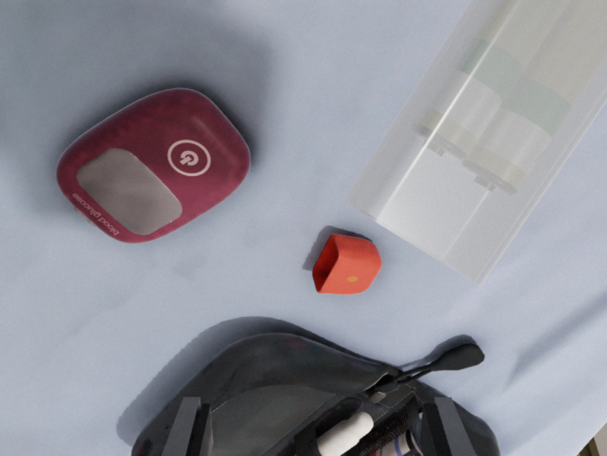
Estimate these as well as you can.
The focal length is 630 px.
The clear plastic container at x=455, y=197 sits 9.8 centimetres from the camera.
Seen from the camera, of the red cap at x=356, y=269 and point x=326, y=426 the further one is point x=326, y=426.
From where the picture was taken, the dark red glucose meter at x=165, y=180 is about 25.5 centimetres away.
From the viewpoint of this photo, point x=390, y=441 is 37.3 centimetres away.
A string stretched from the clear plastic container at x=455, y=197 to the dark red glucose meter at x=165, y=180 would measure 17.7 centimetres.
